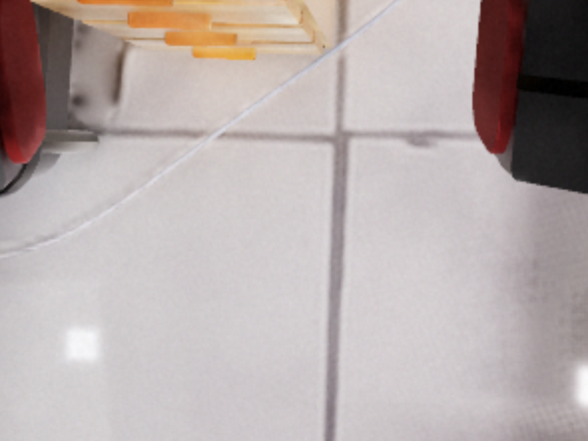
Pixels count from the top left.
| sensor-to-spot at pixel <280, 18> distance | 329 mm |
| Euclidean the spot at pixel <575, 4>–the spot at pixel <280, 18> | 221 mm |
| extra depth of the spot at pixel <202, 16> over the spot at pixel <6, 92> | 193 mm |
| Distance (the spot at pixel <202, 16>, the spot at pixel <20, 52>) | 193 mm |
